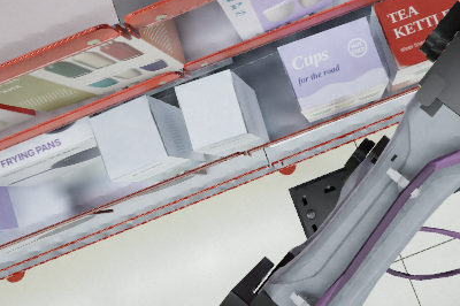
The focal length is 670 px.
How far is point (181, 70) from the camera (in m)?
0.931
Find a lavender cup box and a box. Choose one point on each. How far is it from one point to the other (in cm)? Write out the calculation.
Lavender cup box: at (329, 61), depth: about 97.2 cm
Box: at (228, 101), depth: about 99.4 cm
Difference in the image plane: about 15.9 cm
Depth difference = 99.4 - 97.2 = 2.2 cm
Total distance = sqrt(difference in the image plane^2 + depth difference^2) = sqrt(15.9^2 + 2.2^2) = 16.1 cm
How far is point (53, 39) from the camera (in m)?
0.615
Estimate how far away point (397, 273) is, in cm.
81.9
